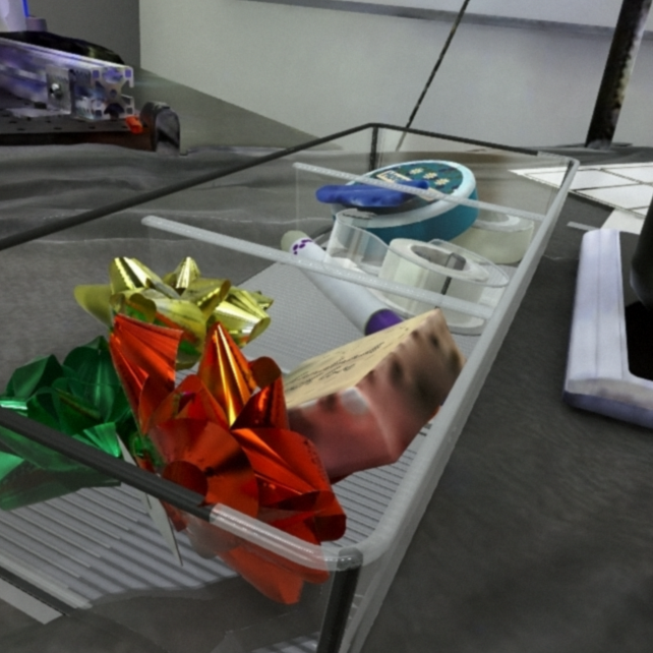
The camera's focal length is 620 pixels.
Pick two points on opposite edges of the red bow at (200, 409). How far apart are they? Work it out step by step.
Physical span: about 4.9 cm
Opposite edges: (110, 350), (336, 498)
Apparent span = sqrt((336 - 110)^2 + (498 - 350)^2) = 270 px
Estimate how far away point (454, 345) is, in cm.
16.5
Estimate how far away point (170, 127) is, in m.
0.43
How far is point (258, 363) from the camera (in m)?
0.12
